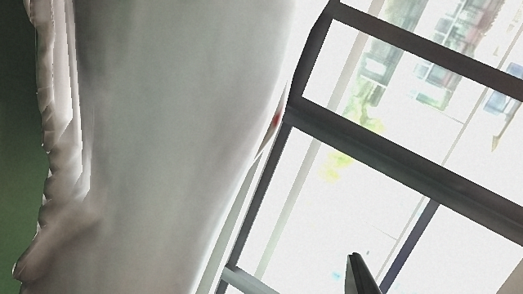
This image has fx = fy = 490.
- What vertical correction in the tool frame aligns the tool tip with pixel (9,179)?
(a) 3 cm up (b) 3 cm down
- b
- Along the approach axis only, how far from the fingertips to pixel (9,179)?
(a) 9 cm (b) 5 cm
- a
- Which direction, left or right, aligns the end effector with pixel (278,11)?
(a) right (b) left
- a
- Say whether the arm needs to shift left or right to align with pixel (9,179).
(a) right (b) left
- b
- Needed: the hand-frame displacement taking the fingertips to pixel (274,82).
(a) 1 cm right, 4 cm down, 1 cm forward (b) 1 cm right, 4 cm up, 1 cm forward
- b
